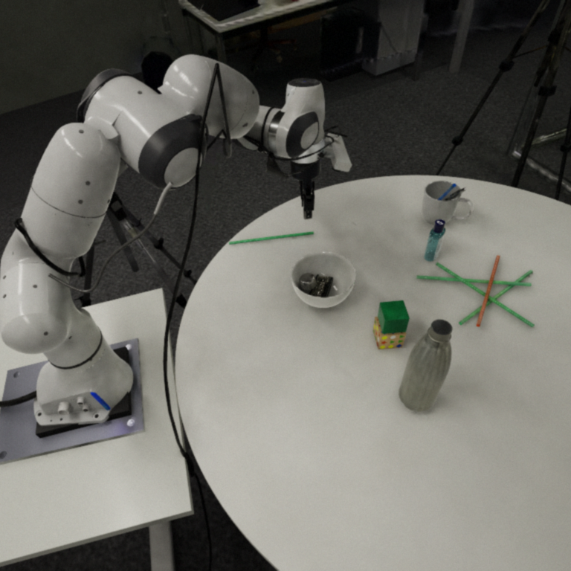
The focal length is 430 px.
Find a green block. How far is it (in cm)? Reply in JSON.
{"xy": [393, 323], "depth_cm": 90.9}
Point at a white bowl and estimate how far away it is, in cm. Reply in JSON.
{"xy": [341, 275], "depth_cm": 109.5}
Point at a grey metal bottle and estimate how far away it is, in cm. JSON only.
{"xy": [431, 355], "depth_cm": 73.1}
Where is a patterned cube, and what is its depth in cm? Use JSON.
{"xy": [398, 340], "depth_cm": 94.9}
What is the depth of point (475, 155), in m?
2.596
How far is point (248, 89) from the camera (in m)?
0.704
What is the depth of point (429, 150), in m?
2.692
